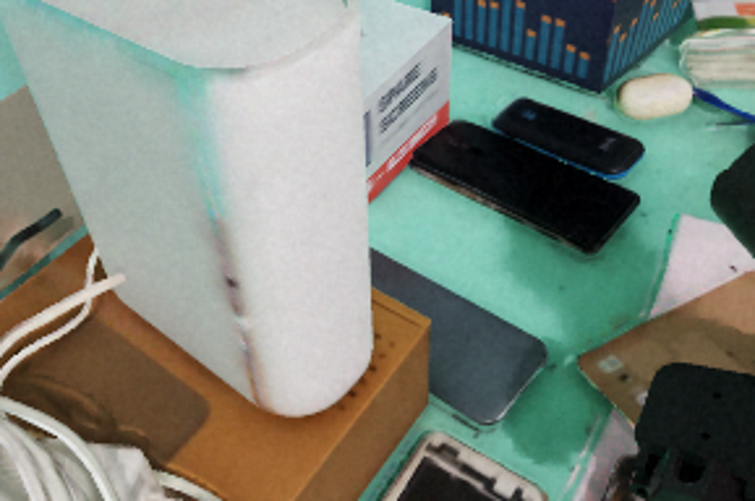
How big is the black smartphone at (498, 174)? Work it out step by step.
Real span ≈ 16.4 cm
Edges: (423, 142), (619, 227)
Span in the image = √((619 − 423)² + (227 − 142)²) = 214 px
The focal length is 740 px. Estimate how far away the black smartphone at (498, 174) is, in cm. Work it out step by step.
Depth = focal length × real span / span in the image = 740 × 16.4 / 214 = 56.7 cm
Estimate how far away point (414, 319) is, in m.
0.41
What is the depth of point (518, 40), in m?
0.68
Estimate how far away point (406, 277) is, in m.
0.52
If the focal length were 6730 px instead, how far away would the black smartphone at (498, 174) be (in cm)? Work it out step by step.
Depth = focal length × real span / span in the image = 6730 × 16.4 / 214 = 515.8 cm
